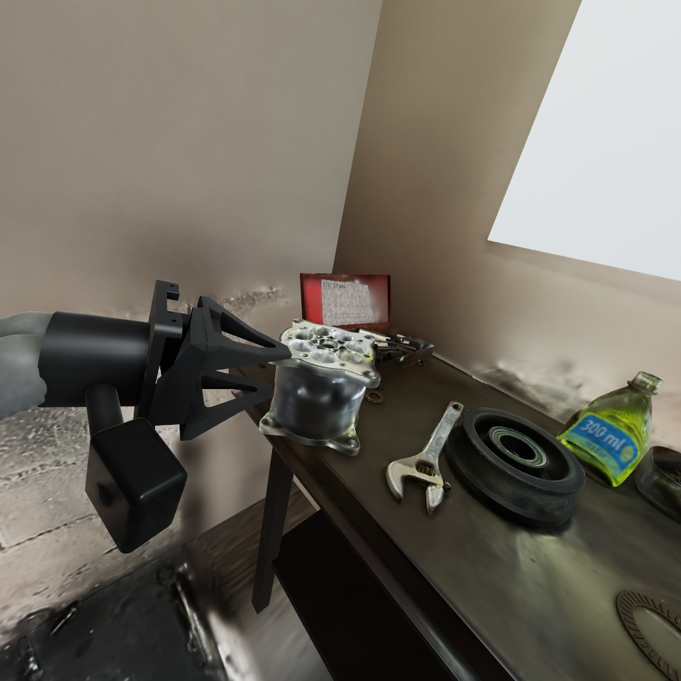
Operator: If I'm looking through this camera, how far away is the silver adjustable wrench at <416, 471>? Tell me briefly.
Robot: Looks like 31.7 cm.
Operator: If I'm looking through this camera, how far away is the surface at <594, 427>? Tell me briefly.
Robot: Looks like 37.8 cm.
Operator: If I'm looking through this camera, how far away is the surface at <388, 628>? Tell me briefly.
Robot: Looks like 67.8 cm.
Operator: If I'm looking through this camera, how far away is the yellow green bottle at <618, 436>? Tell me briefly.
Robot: Looks like 35.7 cm.
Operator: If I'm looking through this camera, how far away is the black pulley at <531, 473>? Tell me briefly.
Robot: Looks like 31.2 cm.
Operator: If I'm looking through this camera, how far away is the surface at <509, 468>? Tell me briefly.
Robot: Looks like 29.4 cm.
